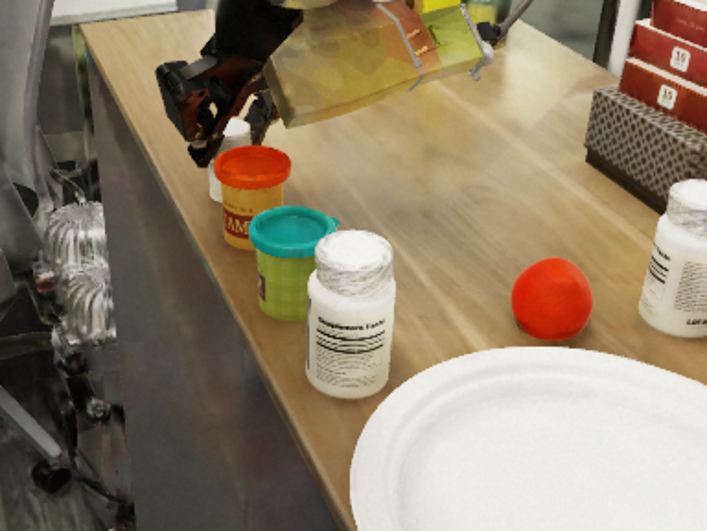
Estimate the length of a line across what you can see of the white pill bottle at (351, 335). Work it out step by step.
Actual size: about 4.5 cm
Edge pixels: (307, 332), (392, 338)
Size in pixels = sqrt((392 - 307)^2 + (338 - 332)^2) = 85 px
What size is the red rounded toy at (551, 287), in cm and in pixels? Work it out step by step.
Actual size: about 4.8 cm
Edge pixels: (551, 258), (551, 341)
Size in pixels = 341 - 258 = 83 px
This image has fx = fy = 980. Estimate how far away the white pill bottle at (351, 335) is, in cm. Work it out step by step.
Distance from the camera = focal length * actual size / size in pixels = 980 * 4.5 / 85 = 51.9 cm
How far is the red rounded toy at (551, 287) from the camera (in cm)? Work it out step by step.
Distance from the camera = focal length * actual size / size in pixels = 980 * 4.8 / 83 = 56.7 cm
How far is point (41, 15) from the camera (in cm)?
155.5
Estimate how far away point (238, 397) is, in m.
1.28
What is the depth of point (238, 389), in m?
1.27
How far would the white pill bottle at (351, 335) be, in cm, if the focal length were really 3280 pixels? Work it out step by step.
Distance from the camera = focal length * actual size / size in pixels = 3280 * 4.5 / 85 = 173.6 cm
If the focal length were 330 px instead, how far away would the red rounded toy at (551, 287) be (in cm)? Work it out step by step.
Distance from the camera = focal length * actual size / size in pixels = 330 * 4.8 / 83 = 19.1 cm
